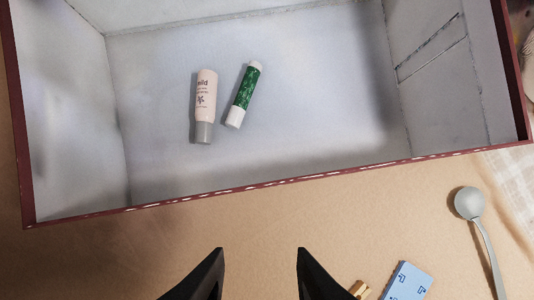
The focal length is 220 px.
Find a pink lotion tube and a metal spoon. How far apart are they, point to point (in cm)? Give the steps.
Pink lotion tube: at (204, 106), depth ≈ 21.5 cm
Metal spoon: at (466, 205), depth ≈ 24.2 cm
Gap across the image ≈ 29.7 cm
Depth gap = 24.2 - 21.5 = 2.7 cm
Total distance = √(gap across the image² + depth gap²) = √(29.7² + 2.7²) = 29.8 cm
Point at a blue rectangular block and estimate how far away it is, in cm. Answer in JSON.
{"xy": [405, 293], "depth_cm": 23.3}
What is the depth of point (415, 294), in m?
0.234
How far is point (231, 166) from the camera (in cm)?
23.4
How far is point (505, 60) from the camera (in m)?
0.142
